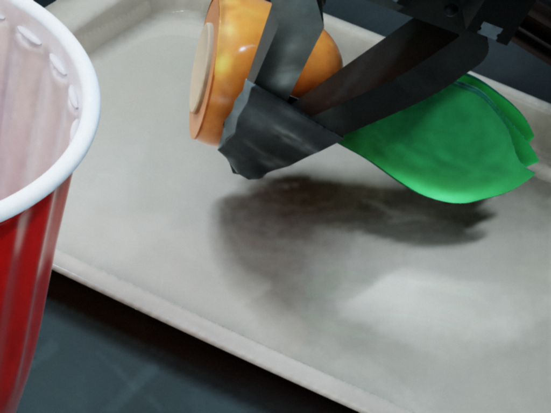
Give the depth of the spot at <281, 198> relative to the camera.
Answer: About 23.4 inches from the camera.
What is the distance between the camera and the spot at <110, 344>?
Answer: The spot at <110, 344> sits about 21.4 inches away.
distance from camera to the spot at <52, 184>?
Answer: Somewhere near 16.2 inches.
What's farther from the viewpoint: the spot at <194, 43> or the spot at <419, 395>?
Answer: The spot at <194, 43> sits farther back.
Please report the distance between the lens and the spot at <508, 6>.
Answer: Close to 18.2 inches.
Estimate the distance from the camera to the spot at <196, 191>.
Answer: I'd say 23.3 inches.
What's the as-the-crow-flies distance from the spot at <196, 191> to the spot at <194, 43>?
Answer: Roughly 2.9 inches in a straight line.
